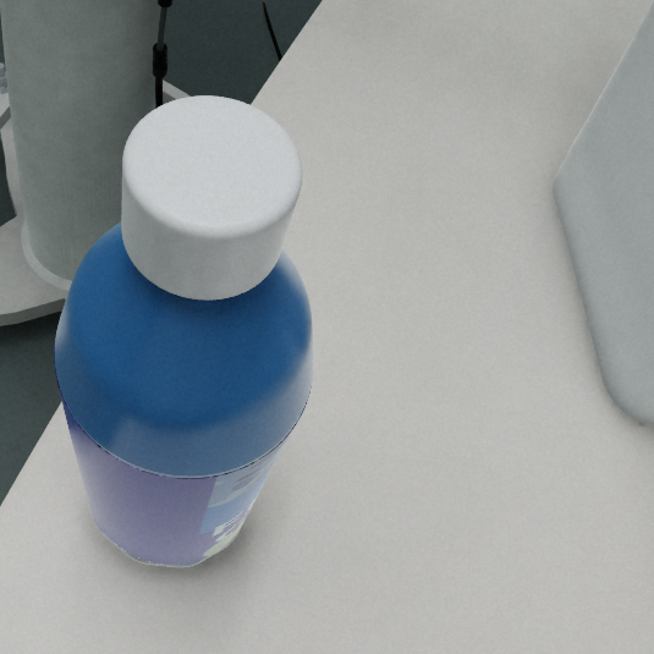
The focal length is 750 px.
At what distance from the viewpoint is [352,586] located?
334 mm

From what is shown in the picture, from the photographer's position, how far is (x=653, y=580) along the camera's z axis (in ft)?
1.190

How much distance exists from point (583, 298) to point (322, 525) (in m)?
0.211

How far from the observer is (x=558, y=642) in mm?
338

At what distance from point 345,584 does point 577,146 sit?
295 mm

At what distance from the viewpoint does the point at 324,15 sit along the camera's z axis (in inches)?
20.33

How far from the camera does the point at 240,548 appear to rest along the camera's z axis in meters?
0.332

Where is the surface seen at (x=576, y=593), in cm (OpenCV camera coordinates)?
(12.1, 13.9, 35.2)

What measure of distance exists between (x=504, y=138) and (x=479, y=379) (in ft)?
0.615

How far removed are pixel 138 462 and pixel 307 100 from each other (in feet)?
1.112

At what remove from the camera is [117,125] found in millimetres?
809

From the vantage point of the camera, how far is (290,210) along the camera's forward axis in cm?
13.6

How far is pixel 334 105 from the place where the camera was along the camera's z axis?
1.554ft

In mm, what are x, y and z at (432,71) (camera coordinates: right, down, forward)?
(75, -181, 512)

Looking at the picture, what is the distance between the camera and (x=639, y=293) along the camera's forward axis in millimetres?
378

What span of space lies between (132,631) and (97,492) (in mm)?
99

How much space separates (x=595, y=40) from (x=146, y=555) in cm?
53.6

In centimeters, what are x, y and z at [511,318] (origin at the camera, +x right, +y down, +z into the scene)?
(10.5, -0.3, 42.4)
